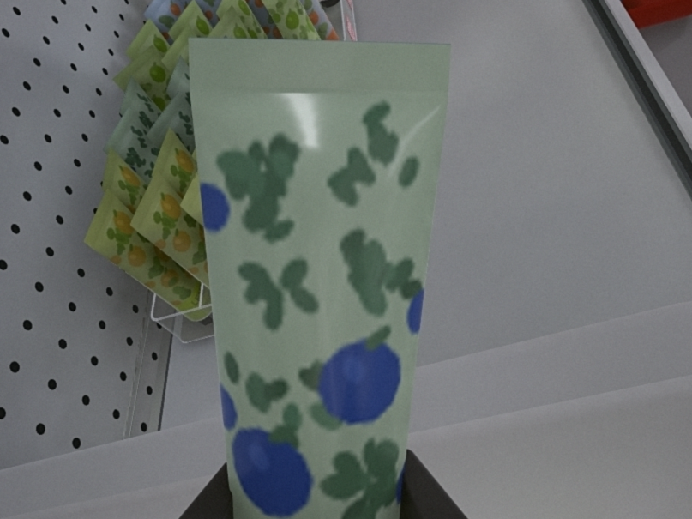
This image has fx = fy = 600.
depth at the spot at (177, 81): 378 mm
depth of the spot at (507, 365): 177 mm
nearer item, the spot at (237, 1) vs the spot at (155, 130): The spot at (155, 130)
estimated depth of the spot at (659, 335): 163 mm
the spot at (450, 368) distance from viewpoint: 184 mm
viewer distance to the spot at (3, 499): 236 mm
